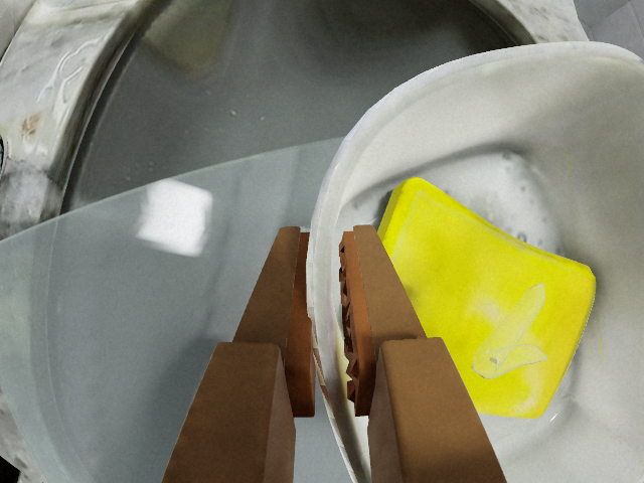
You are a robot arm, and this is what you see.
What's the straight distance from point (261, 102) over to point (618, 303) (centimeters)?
about 31.0 cm
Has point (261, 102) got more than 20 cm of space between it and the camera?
yep
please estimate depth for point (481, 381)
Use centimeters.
about 10.5 cm
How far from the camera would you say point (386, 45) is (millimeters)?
about 249 mm
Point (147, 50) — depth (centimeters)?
about 17.4 cm
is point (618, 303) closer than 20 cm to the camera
yep
